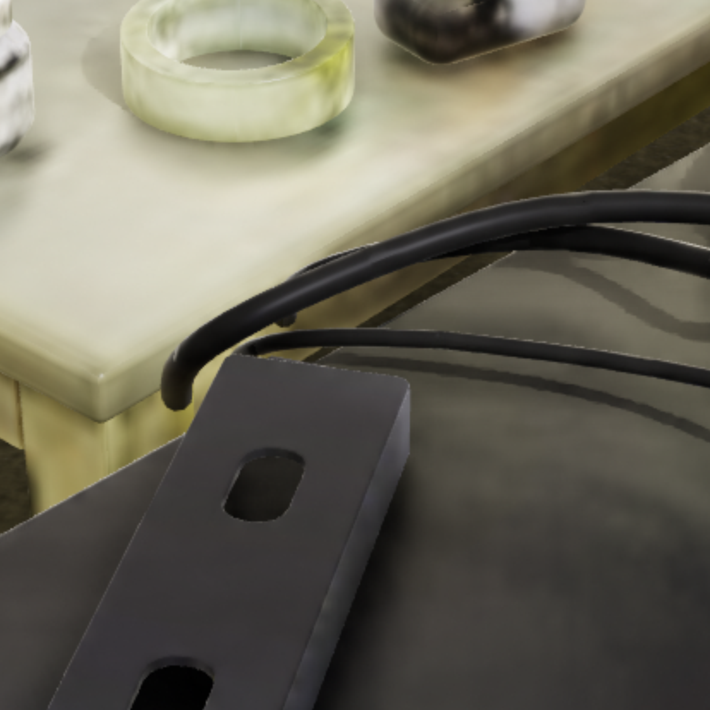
Prompt: What's the z-distance of the surface at (182, 71) from the camera (mm)?
Response: approx. 1150mm

Prompt: What's the z-distance of the surface at (558, 239) from the camera (mm)?
Response: approx. 473mm

Prompt: What's the z-distance of the surface at (357, 602) from the camera (mm)?
Response: approx. 399mm

Prompt: What's the z-distance of the surface at (702, 460) from the camera (mm)?
Response: approx. 431mm

Prompt: What's the z-distance of the surface at (192, 167) from the camera (mm)?
Response: approx. 1138mm

Prompt: What's the z-distance of the surface at (59, 474) from the camera (mm)?
Response: approx. 1084mm

Prompt: what's the real distance the surface at (182, 71) to the surface at (192, 167)
(Unit: mm)
Response: approx. 45mm

